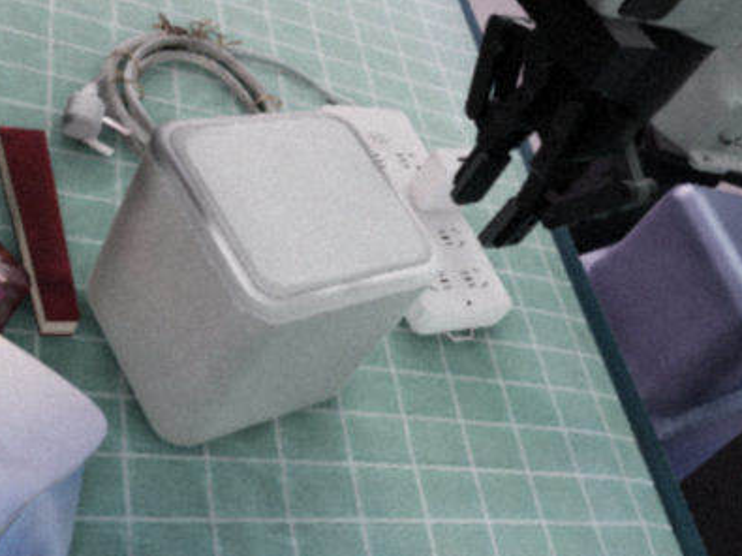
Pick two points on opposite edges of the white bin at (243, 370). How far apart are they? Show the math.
Physical size ≈ 17.2 cm
Opposite edges: (94, 263), (344, 384)
Apparent size = √((344 - 94)² + (384 - 263)²) = 278 px
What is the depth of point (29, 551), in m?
0.489
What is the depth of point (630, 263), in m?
1.153
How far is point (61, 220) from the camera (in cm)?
64.5
